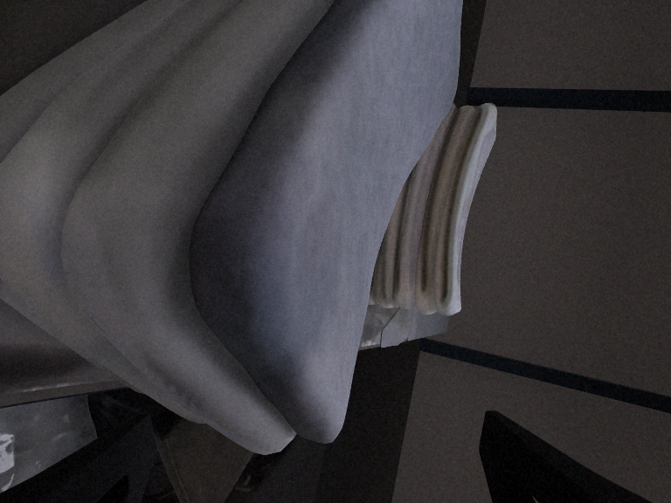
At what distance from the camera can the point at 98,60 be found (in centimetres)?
24.9

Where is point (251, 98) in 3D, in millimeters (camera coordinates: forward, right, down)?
(218, -45, -82)

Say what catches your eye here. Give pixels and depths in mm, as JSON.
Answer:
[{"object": "foam insert", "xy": [356, 143], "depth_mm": 268}]

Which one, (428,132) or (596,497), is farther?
(428,132)

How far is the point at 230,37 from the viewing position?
8.58 inches

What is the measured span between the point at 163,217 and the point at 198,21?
16.6 cm

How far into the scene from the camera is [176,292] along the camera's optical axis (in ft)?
0.53

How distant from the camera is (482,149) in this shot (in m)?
0.89

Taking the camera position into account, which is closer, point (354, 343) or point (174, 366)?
point (174, 366)

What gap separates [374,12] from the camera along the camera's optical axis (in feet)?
0.92

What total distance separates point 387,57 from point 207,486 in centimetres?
117.4

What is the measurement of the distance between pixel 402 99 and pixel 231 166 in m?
0.22

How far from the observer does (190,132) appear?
17.6cm

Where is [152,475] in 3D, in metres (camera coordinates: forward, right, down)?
(1.526, -0.683, 0.836)

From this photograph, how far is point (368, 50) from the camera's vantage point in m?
0.27

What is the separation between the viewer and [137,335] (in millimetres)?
156

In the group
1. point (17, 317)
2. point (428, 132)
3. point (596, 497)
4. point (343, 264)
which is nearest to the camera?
point (596, 497)

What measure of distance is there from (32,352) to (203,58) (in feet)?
0.79
